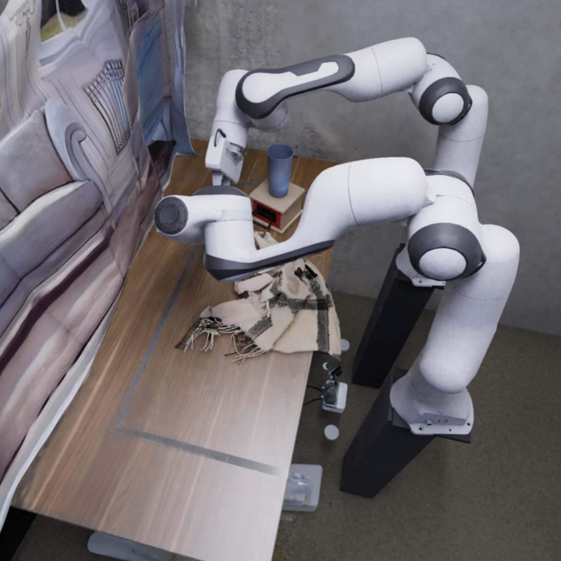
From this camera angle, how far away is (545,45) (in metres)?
1.339

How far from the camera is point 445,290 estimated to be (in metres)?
0.813

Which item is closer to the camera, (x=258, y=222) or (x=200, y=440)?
(x=200, y=440)

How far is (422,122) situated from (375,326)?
0.806 m

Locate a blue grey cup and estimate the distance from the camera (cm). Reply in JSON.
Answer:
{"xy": [283, 166], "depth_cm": 138.7}

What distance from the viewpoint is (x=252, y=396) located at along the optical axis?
1177 millimetres

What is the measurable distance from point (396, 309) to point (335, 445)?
2.492 feet

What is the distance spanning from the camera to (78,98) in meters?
1.014

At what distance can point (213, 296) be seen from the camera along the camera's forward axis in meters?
1.373

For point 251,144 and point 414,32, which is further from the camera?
point 251,144

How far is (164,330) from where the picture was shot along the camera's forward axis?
129.0 cm

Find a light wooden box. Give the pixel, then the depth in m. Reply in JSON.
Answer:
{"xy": [285, 203], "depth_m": 1.490}

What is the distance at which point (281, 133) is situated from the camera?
1.779m

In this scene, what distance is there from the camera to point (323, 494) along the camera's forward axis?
72.10 inches

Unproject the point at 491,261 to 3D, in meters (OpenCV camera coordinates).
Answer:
(0.343, -0.031, 0.694)

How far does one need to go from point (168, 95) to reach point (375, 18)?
78.1 cm

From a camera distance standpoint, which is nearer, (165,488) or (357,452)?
(165,488)

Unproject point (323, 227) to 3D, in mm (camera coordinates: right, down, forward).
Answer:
(71, -88, 707)

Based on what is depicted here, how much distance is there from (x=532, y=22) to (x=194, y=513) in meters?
1.682
